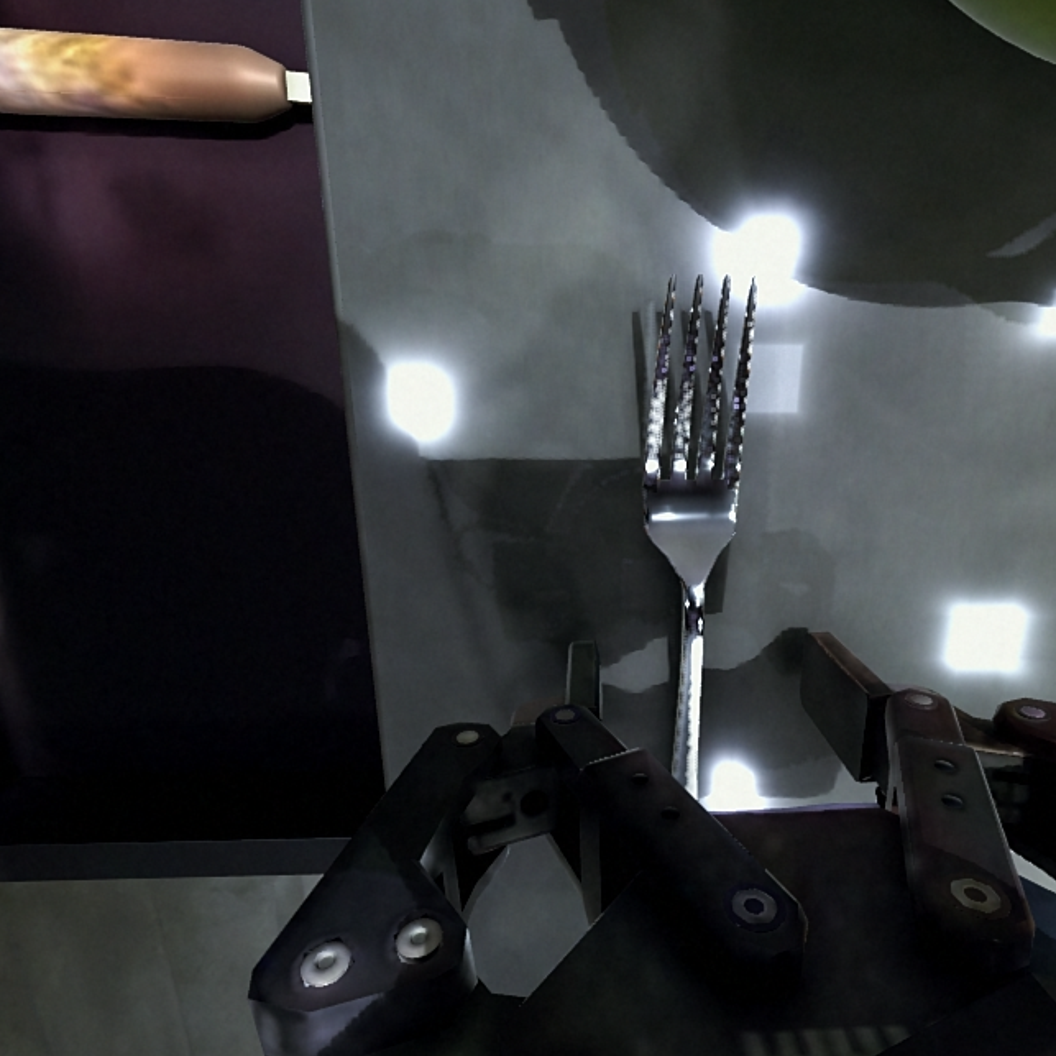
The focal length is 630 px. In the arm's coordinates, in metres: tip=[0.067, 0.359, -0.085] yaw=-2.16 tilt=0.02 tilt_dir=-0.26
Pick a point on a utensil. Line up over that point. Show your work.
Utensil: at (155, 94)
Spot straight below the gripper: (694, 658)
Error right in the image ≈ -0.172 m
Error up in the image ≈ 0.176 m
Image right, in the arm's axes = (cos(yaw), sin(yaw)) = (cos(-2.16), sin(-2.16)) = (-0.556, -0.831)
Image up, in the arm's axes = (-sin(yaw), cos(yaw)) = (0.831, -0.556)
Move = error right × image right + error up × image up = -0.172 × (-0.556, -0.831) + 0.176 × (0.831, -0.556) = (0.242, 0.045) m
New position = tip + move = (0.067, 0.359) + (0.242, 0.045) = (0.309, 0.404) m
Distance to move = √(0.242² + 0.045²) = 0.246 m
Lined up before moving (within 0.02 m)? 0.246 ≥ 0.02, so no
